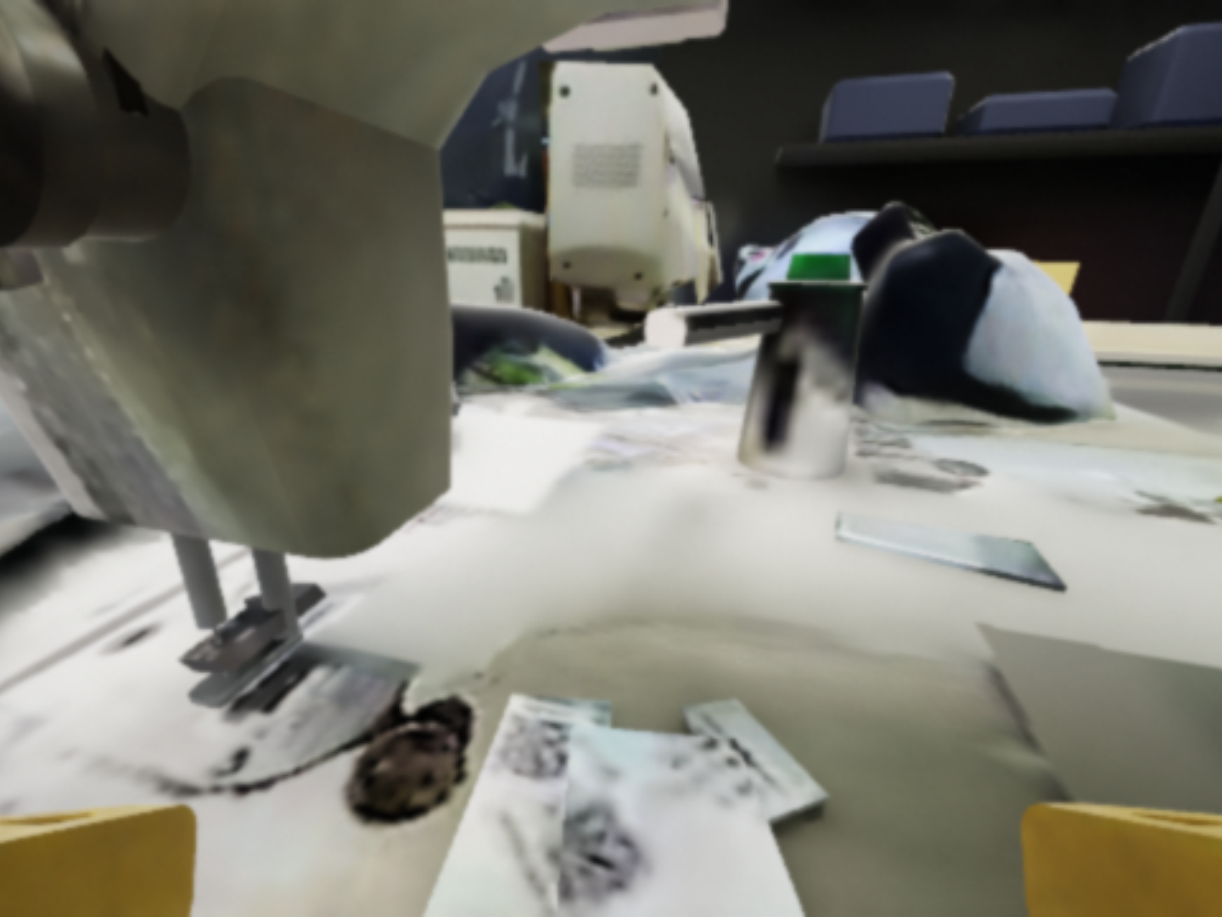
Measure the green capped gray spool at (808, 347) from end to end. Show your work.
Physical size: about 12.4 cm
Endpoints: (787, 478), (825, 252)
Apparent size = sqrt((825 - 787)^2 + (478 - 252)^2) = 229 px
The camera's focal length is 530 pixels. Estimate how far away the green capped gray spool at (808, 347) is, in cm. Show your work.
Distance = focal length * physical size / apparent size = 530 * 12.4 / 229 = 28.7 cm
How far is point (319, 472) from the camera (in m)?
0.095
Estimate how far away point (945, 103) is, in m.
1.419
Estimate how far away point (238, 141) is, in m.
0.072
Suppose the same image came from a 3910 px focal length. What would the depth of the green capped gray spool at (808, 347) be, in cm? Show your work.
Distance = focal length * physical size / apparent size = 3910 * 12.4 / 229 = 211.7 cm
